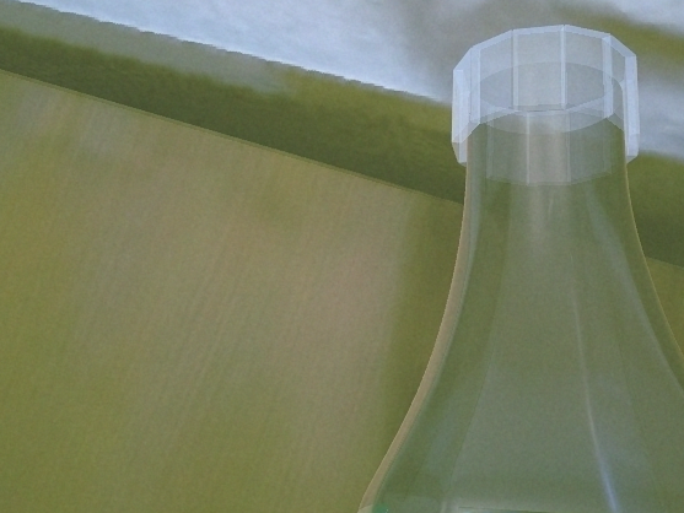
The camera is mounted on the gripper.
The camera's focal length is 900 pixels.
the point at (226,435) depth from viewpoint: 0.190 metres
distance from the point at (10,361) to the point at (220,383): 0.046 metres
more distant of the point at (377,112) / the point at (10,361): the point at (377,112)
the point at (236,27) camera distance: 0.214 metres
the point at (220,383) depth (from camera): 0.193 metres
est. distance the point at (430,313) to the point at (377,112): 0.064 metres
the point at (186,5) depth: 0.210 metres
